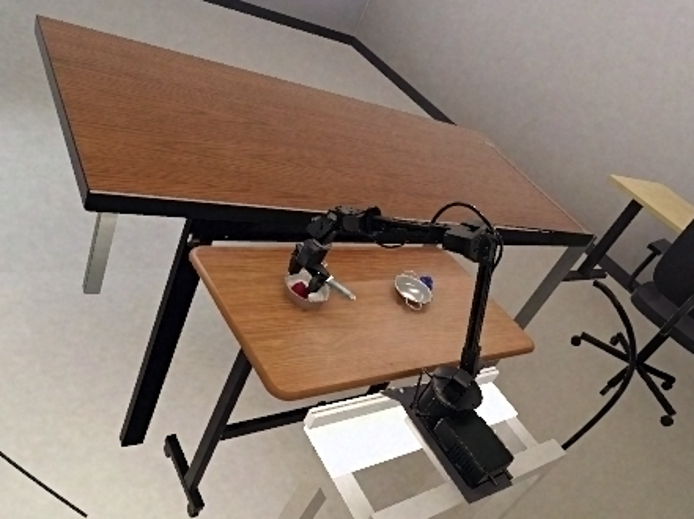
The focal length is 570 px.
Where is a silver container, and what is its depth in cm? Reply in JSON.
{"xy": [409, 290], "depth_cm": 135.8}
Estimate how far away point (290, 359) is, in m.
1.01
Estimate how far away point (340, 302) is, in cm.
120.7
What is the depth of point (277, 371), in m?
0.97
